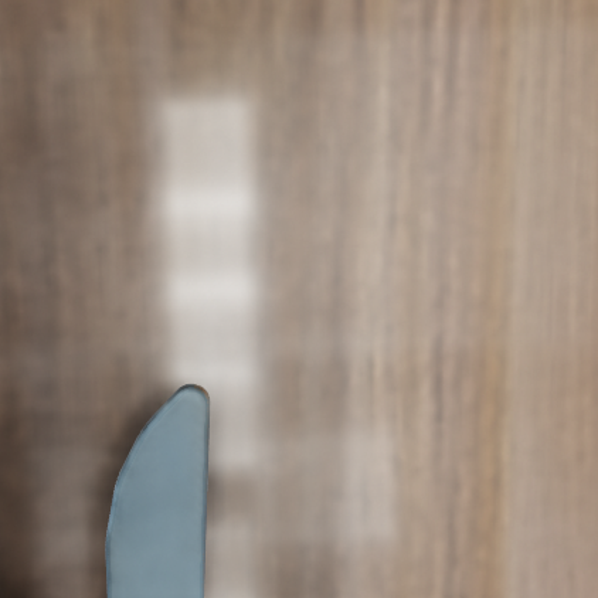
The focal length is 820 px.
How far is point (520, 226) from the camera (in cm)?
14.3
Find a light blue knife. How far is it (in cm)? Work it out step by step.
Location: (138, 559)
Opposite edges: (113, 491), (206, 494)
Apparent size = sqrt((206 - 113)^2 + (494 - 491)^2) = 93 px
True size: about 1.6 cm
Depth = focal length * true size / apparent size = 820 * 1.6 / 93 = 14.1 cm
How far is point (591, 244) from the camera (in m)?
0.145
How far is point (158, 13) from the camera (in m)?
0.135
